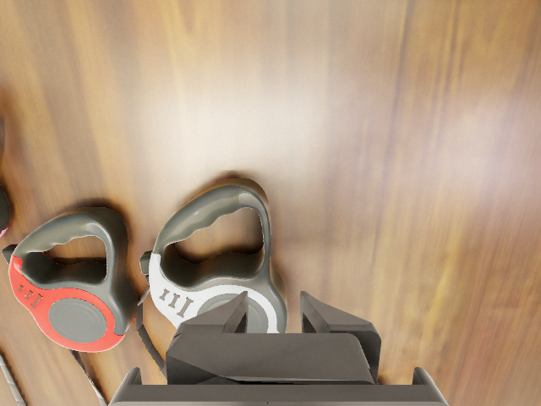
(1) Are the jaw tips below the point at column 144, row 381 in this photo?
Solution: No.
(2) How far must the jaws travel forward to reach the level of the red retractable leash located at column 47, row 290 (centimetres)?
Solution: About 3.5 cm.
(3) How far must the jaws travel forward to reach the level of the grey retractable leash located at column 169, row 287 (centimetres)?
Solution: About 2.9 cm.
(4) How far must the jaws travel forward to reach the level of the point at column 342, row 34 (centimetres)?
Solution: About 4.6 cm.
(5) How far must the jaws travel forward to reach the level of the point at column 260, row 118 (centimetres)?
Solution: About 5.3 cm.
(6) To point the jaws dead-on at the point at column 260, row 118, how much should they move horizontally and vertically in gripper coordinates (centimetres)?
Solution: The alignment correction needed for the point at column 260, row 118 in gripper coordinates is 0.9 cm to the left and 11.3 cm up.
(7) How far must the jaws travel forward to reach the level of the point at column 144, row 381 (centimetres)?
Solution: About 8.2 cm.
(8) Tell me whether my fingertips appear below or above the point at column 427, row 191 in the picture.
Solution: In the picture, the fingertips are below the point at column 427, row 191.
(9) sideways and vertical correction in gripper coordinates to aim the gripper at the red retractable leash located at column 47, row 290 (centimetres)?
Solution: Move 17.4 cm to the left and 1.4 cm down.
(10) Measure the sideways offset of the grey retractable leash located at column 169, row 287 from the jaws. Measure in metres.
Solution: Maybe 0.078 m to the left.
